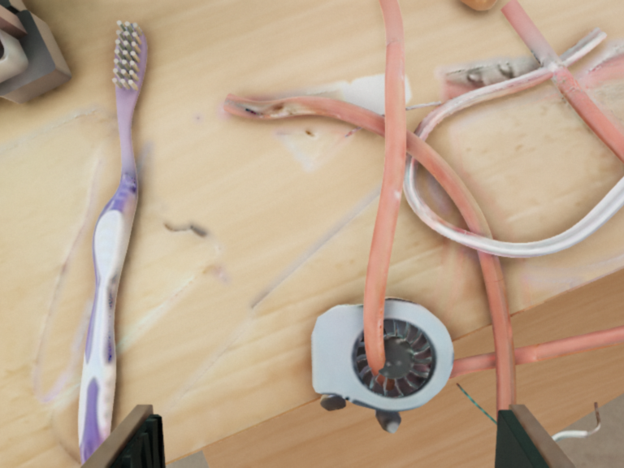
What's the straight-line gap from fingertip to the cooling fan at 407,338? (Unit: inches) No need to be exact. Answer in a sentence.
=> Measured from the fingertips, the cooling fan at 407,338 is 4 inches away.
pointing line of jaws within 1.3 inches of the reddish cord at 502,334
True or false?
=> False.
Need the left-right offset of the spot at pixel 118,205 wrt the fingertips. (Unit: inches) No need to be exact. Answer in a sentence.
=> In the left-right direction, the spot at pixel 118,205 is displaced from the claw by 3 inches to the left.
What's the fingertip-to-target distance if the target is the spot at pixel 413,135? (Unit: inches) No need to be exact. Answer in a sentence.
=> The spot at pixel 413,135 lies roughly 5 inches from the fingertips.
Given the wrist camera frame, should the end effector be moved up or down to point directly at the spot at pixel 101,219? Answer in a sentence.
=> Aiming the end effector at the spot at pixel 101,219 requires, in the camera image, a move up.
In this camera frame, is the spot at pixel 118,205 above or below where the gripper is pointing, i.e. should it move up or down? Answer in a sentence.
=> The gripper, to aim squarely at the spot at pixel 118,205, must move in the image up.
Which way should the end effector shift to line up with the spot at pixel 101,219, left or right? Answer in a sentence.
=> The side of the gripper that the spot at pixel 101,219 is on is the left.
